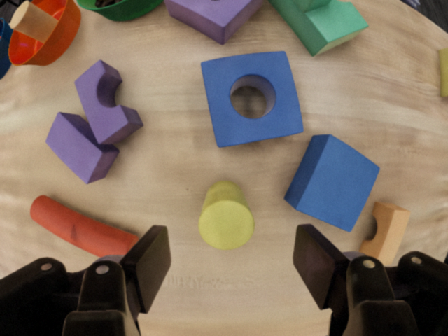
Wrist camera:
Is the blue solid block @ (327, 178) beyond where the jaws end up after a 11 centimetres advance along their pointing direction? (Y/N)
N.
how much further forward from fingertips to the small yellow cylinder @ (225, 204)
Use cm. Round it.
4 centimetres.
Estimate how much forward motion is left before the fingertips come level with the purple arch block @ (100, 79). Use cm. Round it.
7 centimetres.
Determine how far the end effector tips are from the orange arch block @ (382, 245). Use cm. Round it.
21 centimetres.
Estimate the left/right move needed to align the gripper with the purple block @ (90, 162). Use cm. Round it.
Left: 13 centimetres.
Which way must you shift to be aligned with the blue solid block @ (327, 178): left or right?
Right.
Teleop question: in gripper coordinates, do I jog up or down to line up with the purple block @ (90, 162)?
Up.
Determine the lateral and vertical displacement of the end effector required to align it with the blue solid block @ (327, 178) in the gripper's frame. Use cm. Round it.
Right: 9 centimetres, up: 2 centimetres.
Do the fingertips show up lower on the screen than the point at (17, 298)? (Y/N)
N.
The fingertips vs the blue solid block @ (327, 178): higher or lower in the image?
Lower.
